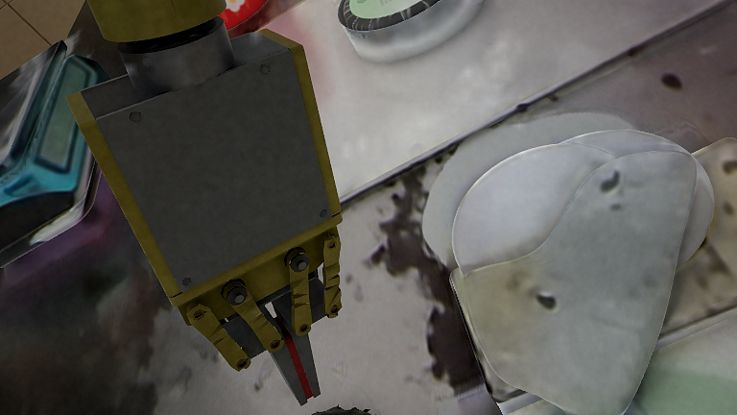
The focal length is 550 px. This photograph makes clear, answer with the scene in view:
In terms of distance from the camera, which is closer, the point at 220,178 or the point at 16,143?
the point at 220,178

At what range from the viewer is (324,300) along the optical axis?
30.4 centimetres

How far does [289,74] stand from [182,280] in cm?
10.2

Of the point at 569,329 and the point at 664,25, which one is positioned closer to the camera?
the point at 569,329

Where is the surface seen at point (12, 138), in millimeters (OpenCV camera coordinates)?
(-479, -92, 735)

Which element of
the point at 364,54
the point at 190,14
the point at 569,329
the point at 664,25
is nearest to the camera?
the point at 190,14

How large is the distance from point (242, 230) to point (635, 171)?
10.25 inches

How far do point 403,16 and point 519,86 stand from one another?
0.565ft

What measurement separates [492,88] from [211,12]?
0.407m

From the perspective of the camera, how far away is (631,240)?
13.12 inches

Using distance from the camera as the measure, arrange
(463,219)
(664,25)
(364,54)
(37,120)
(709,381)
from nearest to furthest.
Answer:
(709,381), (463,219), (664,25), (364,54), (37,120)

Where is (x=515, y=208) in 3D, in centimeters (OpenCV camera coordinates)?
(10.6, 0.1, 39.4)

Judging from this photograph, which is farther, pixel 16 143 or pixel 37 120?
pixel 37 120

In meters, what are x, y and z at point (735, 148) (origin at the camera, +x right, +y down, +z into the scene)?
(0.234, -0.038, 0.348)

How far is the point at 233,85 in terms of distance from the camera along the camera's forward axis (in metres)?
0.217

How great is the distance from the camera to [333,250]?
0.289 meters

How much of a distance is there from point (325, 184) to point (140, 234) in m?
0.086

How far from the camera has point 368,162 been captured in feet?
1.897

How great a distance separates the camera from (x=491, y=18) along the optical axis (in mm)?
635

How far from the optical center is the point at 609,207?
0.350m

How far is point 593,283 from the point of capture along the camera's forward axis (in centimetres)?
32.7

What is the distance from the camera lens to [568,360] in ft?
1.010

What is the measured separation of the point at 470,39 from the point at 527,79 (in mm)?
114
